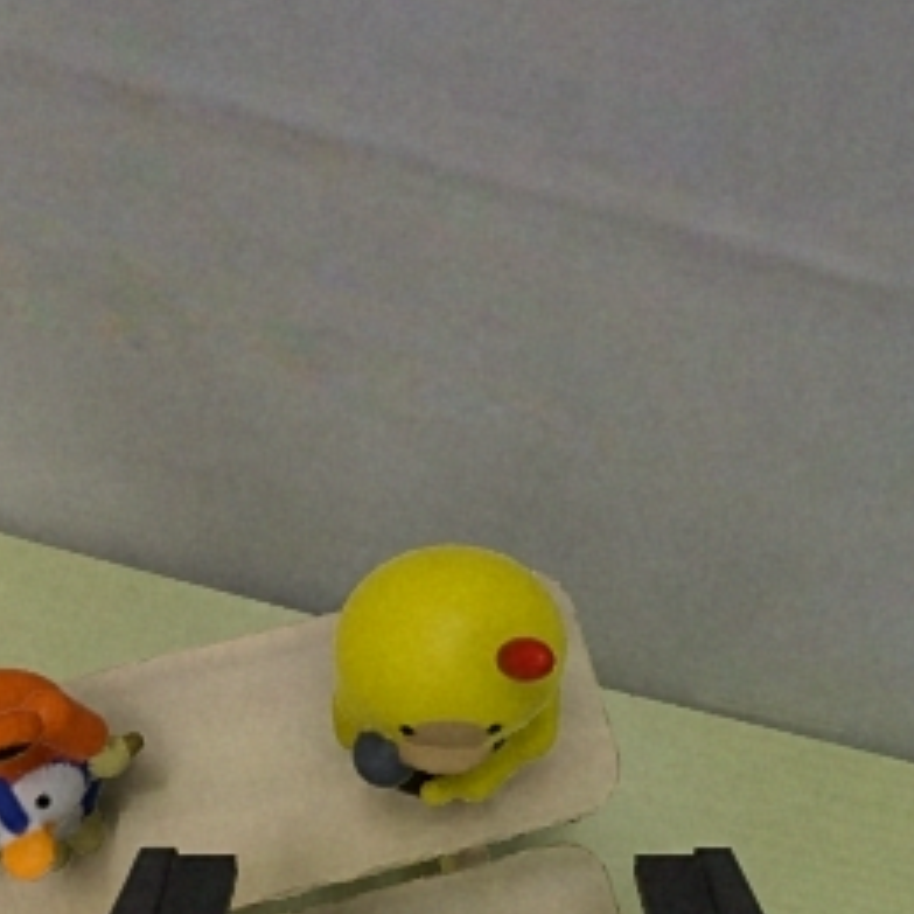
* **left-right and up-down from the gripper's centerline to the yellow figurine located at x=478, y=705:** 0.7 cm right and 0.8 cm up
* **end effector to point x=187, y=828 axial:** 5.7 cm
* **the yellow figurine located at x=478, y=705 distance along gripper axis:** 3.4 cm
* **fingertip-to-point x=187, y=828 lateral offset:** 4.6 cm left
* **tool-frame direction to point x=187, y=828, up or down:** down
